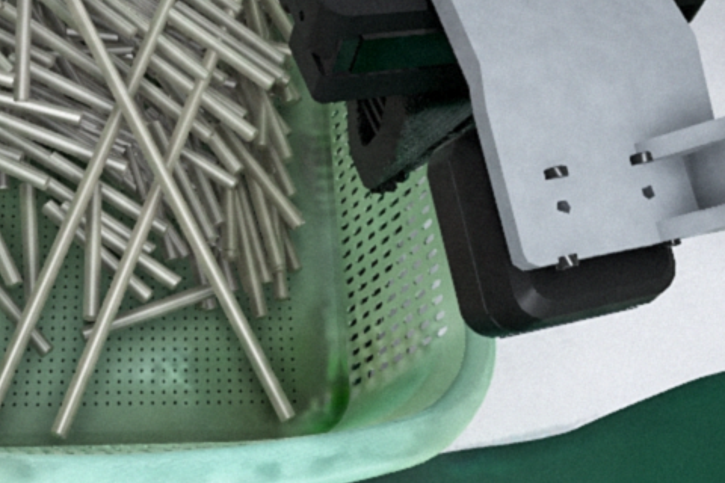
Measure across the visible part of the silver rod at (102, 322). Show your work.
Physical size ~ 10.2 cm
Endpoints: (57, 437), (158, 185)
Size in pixels = sqrt((158 - 57)**2 + (437 - 185)**2) = 271 px
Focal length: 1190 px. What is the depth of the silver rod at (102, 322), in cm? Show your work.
Distance from the camera = focal length * physical size / size in pixels = 1190 * 10.2 / 271 = 44.8 cm
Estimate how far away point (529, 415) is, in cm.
47.3
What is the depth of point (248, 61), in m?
0.493
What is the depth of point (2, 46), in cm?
49.3
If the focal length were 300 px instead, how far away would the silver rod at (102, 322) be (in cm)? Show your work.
Distance from the camera = focal length * physical size / size in pixels = 300 * 10.2 / 271 = 11.3 cm
